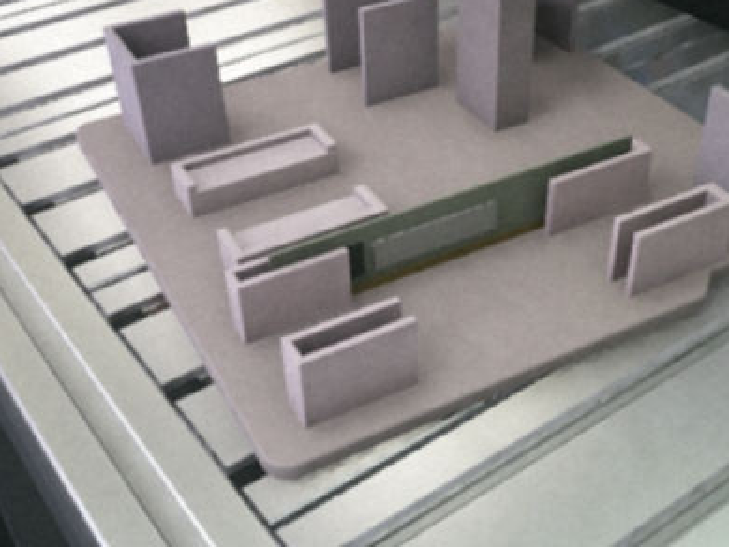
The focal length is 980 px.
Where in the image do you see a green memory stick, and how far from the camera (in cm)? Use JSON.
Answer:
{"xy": [413, 242], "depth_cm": 30.7}

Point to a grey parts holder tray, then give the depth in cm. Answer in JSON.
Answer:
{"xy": [506, 62], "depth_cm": 36.9}

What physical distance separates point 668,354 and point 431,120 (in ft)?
0.481

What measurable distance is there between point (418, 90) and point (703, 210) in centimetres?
15.2

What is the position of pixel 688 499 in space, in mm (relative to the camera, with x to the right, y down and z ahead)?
(85, 59, 253)

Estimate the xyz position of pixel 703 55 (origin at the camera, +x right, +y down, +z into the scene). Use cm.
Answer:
(15.5, -9.9, 44.4)

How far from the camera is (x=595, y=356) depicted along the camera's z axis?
29.2 centimetres

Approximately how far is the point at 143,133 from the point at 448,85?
13.0 cm

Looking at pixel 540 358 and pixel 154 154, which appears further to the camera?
pixel 154 154

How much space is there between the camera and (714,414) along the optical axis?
0.271m

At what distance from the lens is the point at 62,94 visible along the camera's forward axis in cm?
44.5

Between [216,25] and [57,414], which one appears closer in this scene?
[57,414]

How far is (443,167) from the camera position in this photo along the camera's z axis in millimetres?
366

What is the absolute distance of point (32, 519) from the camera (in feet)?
2.774

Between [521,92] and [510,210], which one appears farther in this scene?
[521,92]

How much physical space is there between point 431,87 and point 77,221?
156 mm

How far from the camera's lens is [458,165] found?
0.366 meters

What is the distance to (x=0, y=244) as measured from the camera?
35.1cm

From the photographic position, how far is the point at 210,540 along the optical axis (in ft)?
0.807
